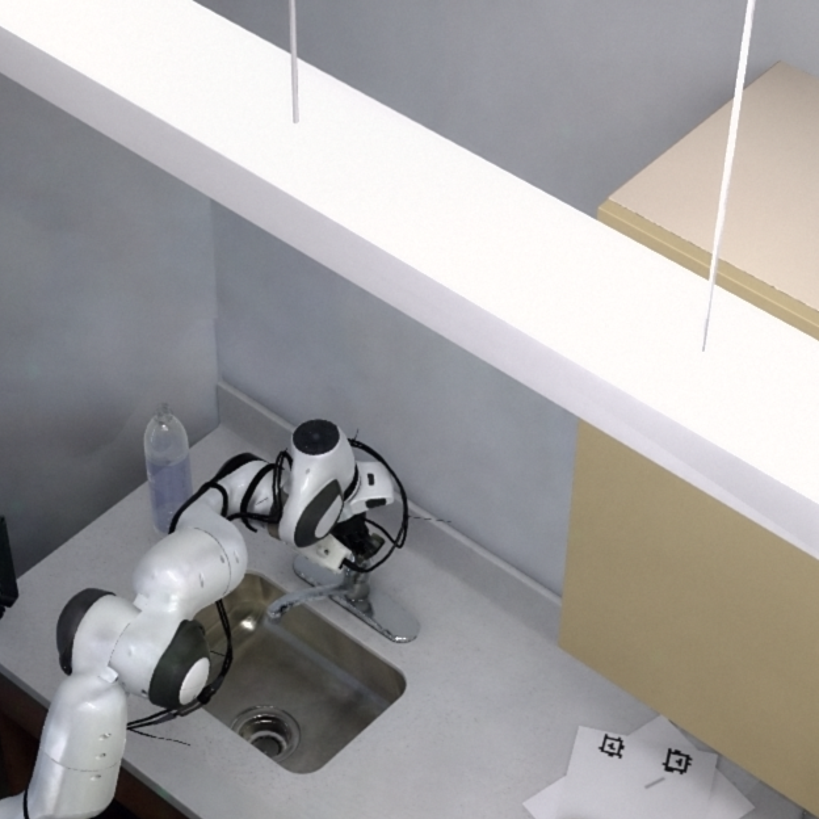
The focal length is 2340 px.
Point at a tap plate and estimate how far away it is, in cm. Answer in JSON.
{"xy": [369, 612], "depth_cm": 378.8}
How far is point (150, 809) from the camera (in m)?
3.722
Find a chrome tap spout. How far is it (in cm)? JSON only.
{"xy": [286, 605], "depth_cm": 363.2}
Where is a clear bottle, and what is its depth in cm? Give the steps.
Pixel: (175, 449)
Endpoints: (147, 472), (190, 467)
Span in the image = √((190 - 147)² + (472 - 467)²) = 43 px
Real span ≈ 7.0 cm
Distance from the camera = focal length × real span / span in the image = 2340 × 7.0 / 43 = 380.9 cm
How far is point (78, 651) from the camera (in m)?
3.086
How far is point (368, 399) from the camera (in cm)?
375.4
